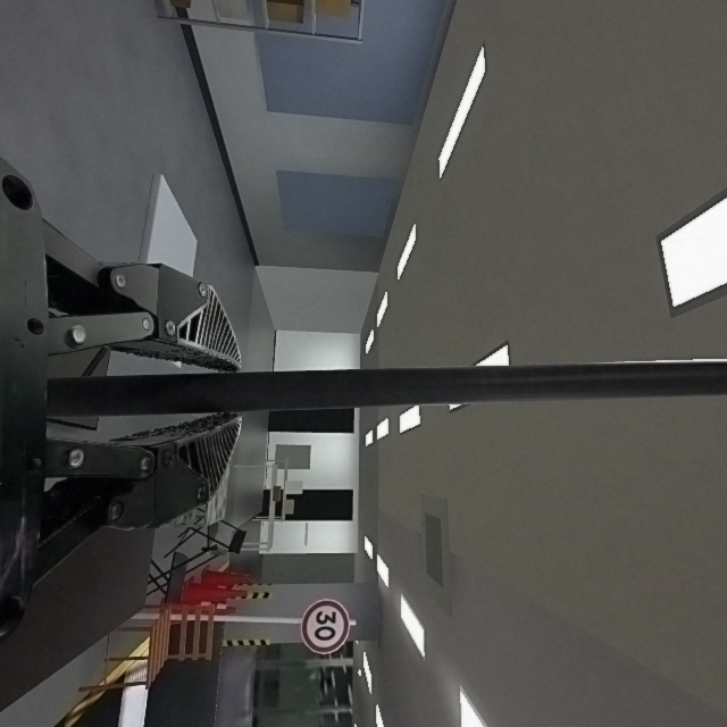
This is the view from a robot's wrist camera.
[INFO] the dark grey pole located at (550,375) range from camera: 18.9 centimeters
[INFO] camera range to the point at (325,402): 18.3 centimeters
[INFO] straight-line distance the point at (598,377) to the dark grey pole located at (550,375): 2.2 centimeters
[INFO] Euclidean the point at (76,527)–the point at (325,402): 10.1 centimeters
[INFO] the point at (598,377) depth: 19.0 centimeters
